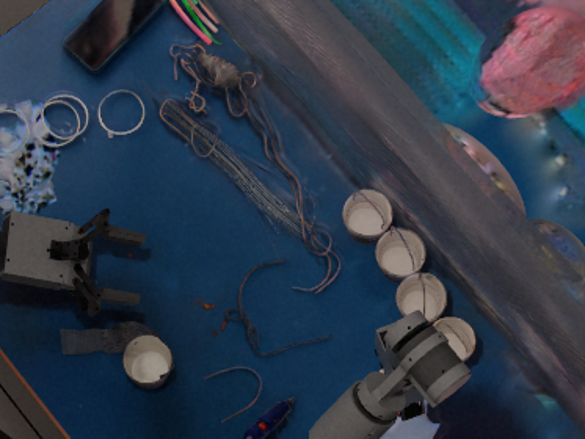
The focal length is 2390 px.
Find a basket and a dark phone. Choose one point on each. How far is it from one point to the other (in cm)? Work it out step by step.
Basket: pixel (399, 254), depth ≈ 358.2 cm
Dark phone: pixel (143, 3), depth ≈ 372.9 cm
Offset across the image ≈ 54.4 cm
Depth offset = 372.9 - 358.2 = 14.7 cm
Straight-line distance = √(offset across the image² + depth offset²) = √(54.4² + 14.7²) = 56.4 cm
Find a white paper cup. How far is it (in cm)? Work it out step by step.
Position in the image: (156, 361)
Opposite edges: (129, 343), (166, 380)
Span in the image = √((166 - 129)² + (380 - 343)²) = 52 px
Actual span ≈ 7.8 cm
Distance = focal length · actual span / span in the image = 2390 · 7.8 / 52 = 358.5 cm
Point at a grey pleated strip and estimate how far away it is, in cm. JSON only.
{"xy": [109, 342], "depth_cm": 355.2}
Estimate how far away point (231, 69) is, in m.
3.66
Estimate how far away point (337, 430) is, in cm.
299.3
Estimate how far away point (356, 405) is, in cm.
297.8
